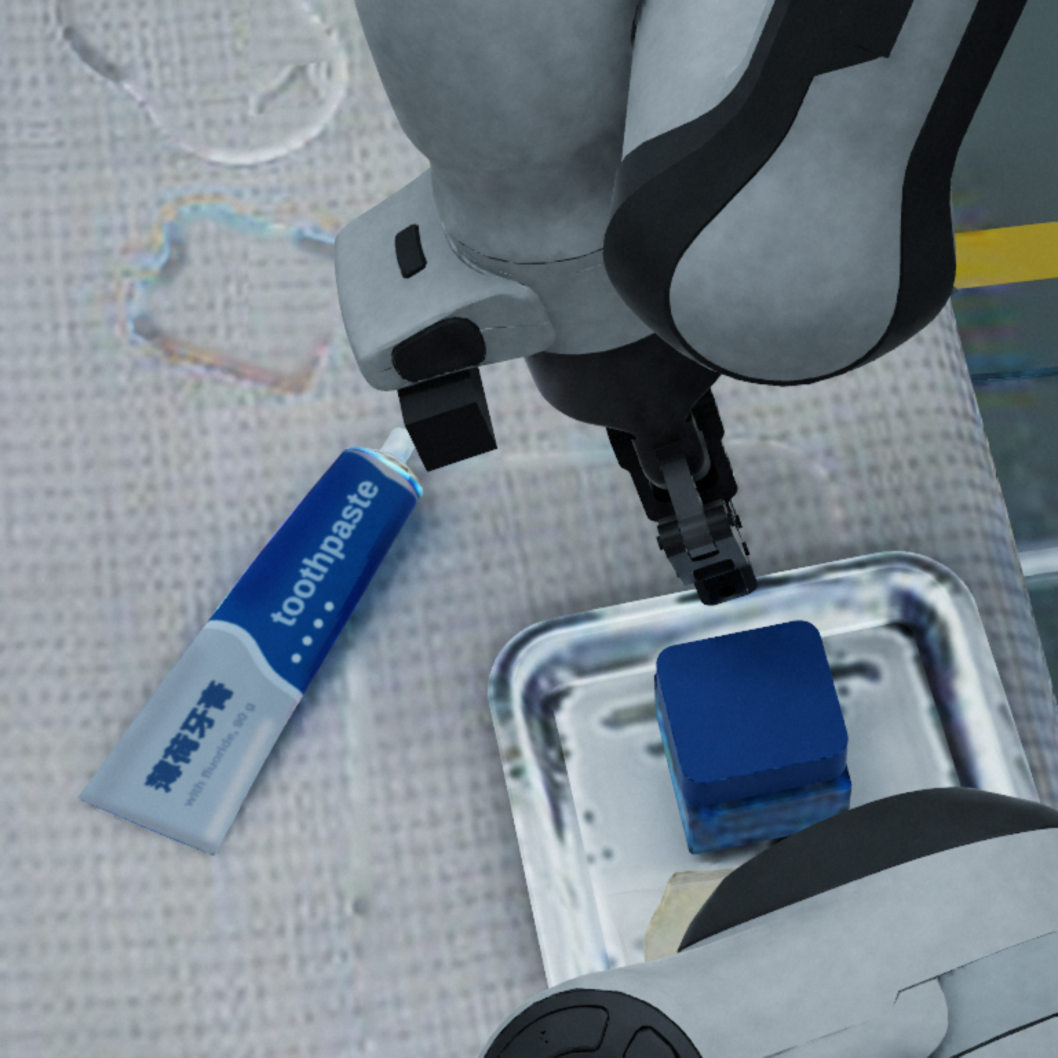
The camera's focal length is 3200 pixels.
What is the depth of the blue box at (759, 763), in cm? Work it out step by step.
Physical size: about 7.9 cm
Opposite edges: (732, 633), (775, 838)
Size in pixels = sqrt((775 - 732)^2 + (838 - 633)^2) = 209 px
Distance = focal length * physical size / size in pixels = 3200 * 7.9 / 209 = 121.0 cm
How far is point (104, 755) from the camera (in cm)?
122.8
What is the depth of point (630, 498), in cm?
127.0
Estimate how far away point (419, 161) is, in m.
1.354
